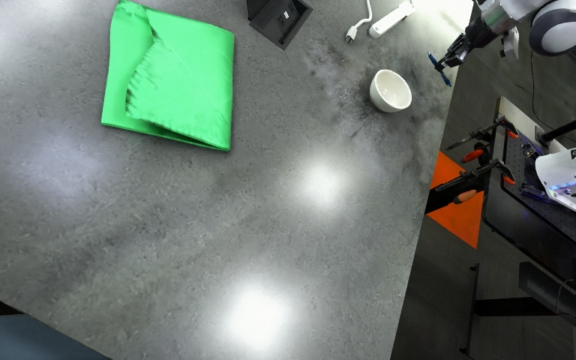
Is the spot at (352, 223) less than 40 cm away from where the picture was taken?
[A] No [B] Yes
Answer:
A
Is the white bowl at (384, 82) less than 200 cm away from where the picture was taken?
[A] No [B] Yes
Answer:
B
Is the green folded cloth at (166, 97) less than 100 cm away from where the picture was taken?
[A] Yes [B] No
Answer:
A
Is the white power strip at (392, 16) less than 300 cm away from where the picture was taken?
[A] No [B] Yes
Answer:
B
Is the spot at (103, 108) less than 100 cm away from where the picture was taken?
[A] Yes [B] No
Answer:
A
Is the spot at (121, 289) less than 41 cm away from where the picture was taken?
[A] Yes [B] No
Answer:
B
